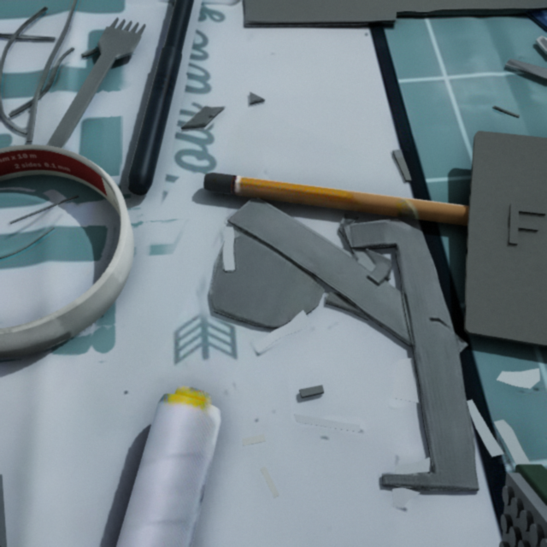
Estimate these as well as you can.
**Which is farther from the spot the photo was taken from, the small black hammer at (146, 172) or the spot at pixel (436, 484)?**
the small black hammer at (146, 172)

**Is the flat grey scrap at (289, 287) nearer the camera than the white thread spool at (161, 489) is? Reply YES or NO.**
NO

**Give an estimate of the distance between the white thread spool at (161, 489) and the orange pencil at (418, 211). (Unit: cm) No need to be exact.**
14 cm

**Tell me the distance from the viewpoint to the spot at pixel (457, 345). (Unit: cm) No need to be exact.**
23 cm

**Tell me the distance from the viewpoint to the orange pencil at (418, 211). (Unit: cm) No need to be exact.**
26 cm

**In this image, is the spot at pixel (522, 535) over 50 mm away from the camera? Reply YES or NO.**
YES

